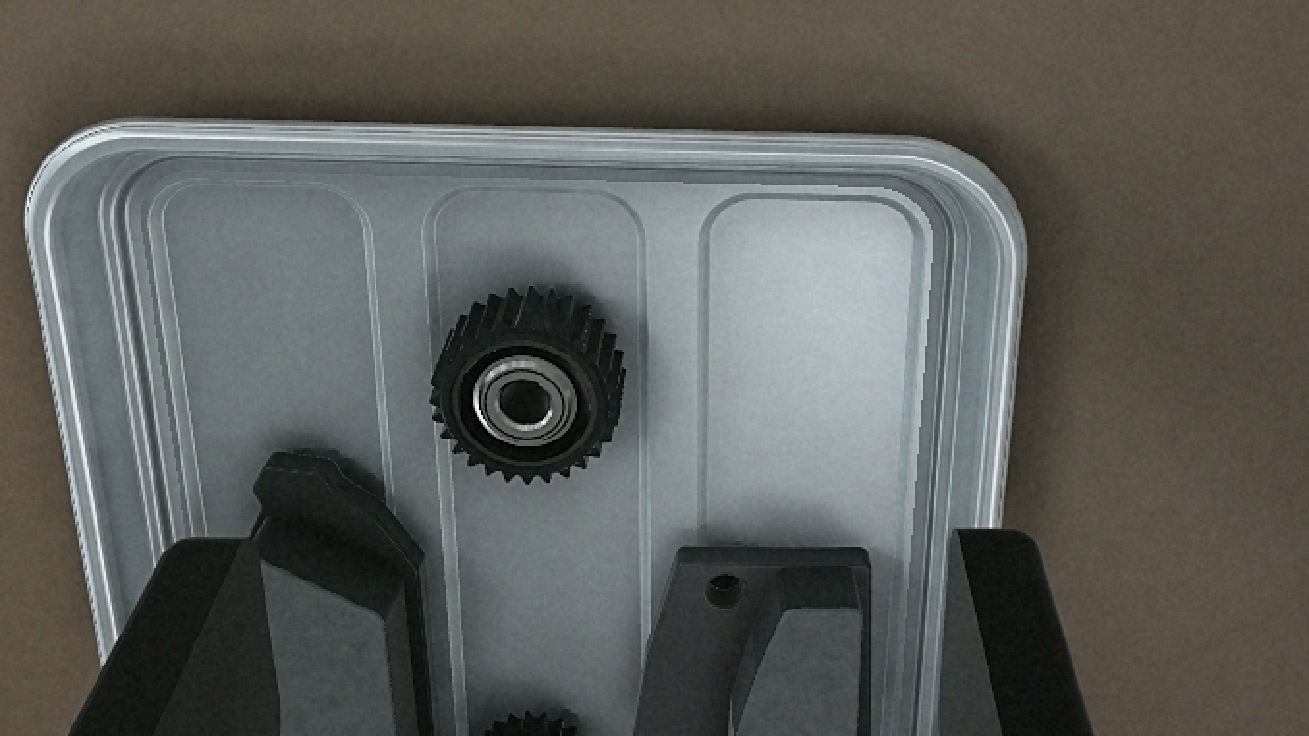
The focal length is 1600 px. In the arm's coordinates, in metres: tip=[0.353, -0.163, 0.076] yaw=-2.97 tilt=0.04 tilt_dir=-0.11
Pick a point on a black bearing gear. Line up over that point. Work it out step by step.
Black bearing gear: pixel (506, 356)
Going straight down, the gripper lands at: (680, 153)
Error right in the image: about -0.026 m
Error up in the image: about -0.034 m
Image right, in the arm's axes = (cos(yaw), sin(yaw)) = (cos(-2.97), sin(-2.97)) = (-0.985, -0.171)
Image up, in the arm's axes = (-sin(yaw), cos(yaw)) = (0.171, -0.985)
Move = error right * image right + error up * image up = -0.026 * (-0.985, -0.171) + (-0.034) * (0.171, -0.985) = (0.020, 0.038) m
Target = tip + move = (0.353, -0.163) + (0.020, 0.038) = (0.373, -0.125) m
Length of the move = sqrt(0.020^2 + 0.038^2) = 0.043 m
Lined up before moving (within 0.02 m)? 0.043 >= 0.02, so no
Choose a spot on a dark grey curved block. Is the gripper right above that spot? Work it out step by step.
Dark grey curved block: pixel (790, 713)
Going straight down, the gripper lands at: (680, 153)
Error right in the image: about 0.017 m
Error up in the image: about -0.095 m
Image right, in the arm's axes = (cos(yaw), sin(yaw)) = (cos(-2.97), sin(-2.97)) = (-0.985, -0.171)
Image up, in the arm's axes = (-sin(yaw), cos(yaw)) = (0.171, -0.985)
Move = error right * image right + error up * image up = 0.017 * (-0.985, -0.171) + (-0.095) * (0.171, -0.985) = (-0.033, 0.091) m
Target = tip + move = (0.353, -0.163) + (-0.033, 0.091) = (0.320, -0.072) m
Length of the move = sqrt((-0.033)^2 + 0.091^2) = 0.097 m
Lined up (within 0.02 m)? 0.097 >= 0.02, so no
